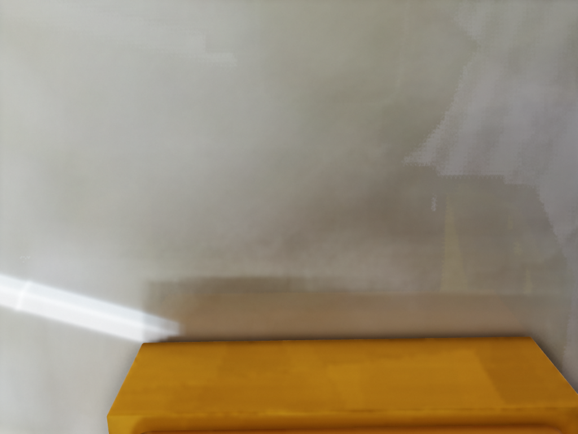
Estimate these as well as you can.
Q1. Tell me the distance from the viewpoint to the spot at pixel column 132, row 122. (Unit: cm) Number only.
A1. 8.5

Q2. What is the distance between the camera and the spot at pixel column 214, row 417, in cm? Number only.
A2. 7.7

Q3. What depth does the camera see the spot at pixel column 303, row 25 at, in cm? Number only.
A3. 8.1

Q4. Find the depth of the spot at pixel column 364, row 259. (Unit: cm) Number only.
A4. 9.1

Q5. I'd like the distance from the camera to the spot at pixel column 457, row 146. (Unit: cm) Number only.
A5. 8.6

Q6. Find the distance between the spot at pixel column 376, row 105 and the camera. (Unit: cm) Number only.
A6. 8.4

